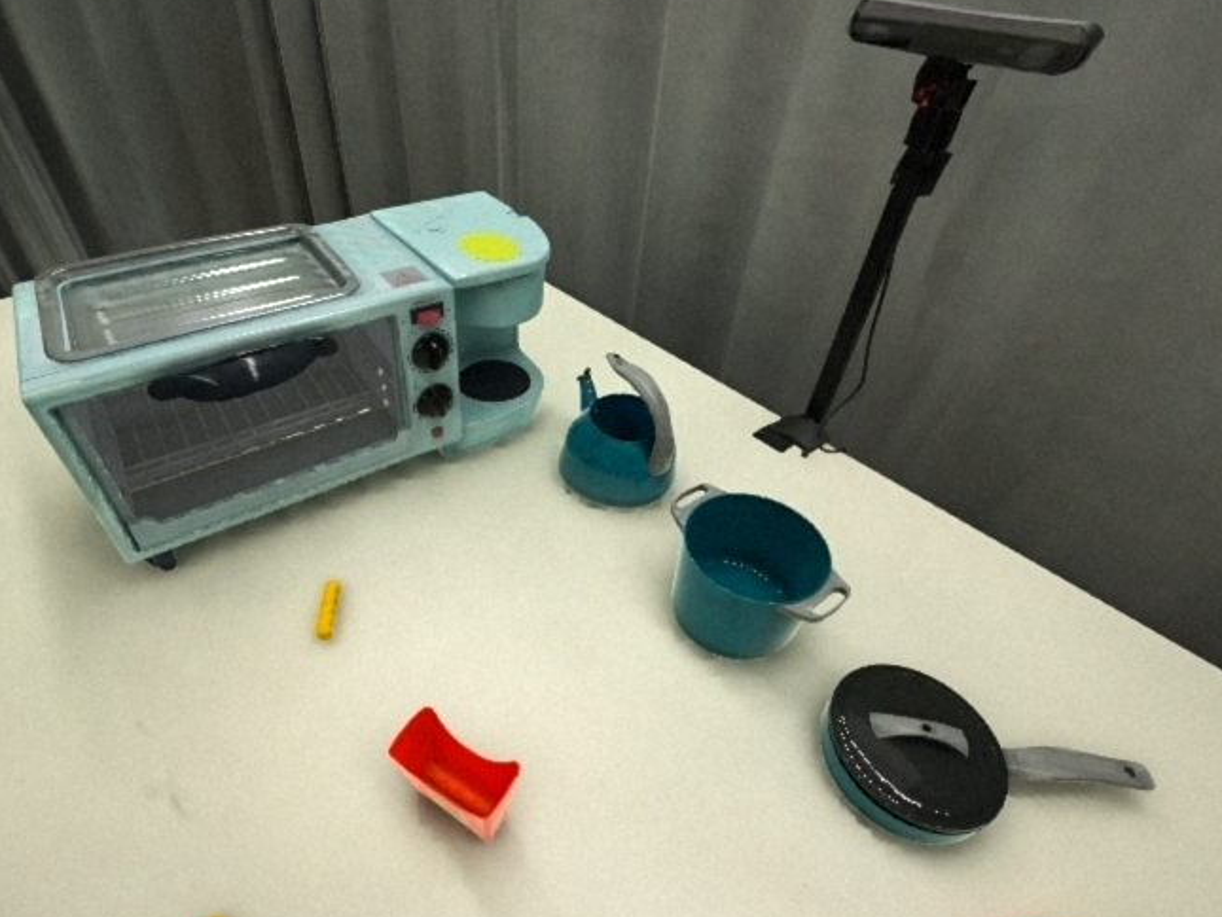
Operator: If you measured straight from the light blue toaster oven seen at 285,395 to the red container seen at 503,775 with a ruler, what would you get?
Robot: 0.335 m
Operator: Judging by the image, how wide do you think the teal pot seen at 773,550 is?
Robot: 0.117 m
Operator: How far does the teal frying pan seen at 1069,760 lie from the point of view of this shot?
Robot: 0.424 m
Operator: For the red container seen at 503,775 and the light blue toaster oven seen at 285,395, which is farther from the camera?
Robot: the light blue toaster oven
